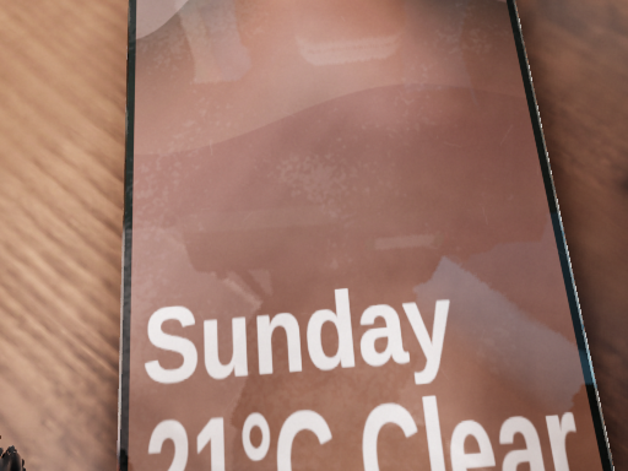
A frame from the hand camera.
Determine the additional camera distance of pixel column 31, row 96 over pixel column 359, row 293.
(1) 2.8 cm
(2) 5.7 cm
(1)
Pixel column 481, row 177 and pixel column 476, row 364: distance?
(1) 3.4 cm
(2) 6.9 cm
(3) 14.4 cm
(1)
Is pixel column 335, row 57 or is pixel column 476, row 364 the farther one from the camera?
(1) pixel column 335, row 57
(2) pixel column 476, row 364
(1)
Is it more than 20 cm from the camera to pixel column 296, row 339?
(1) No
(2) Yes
(1)
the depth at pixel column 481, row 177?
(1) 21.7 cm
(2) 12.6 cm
(2)
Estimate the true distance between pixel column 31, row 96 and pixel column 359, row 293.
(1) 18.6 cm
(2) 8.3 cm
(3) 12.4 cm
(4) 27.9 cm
(2)
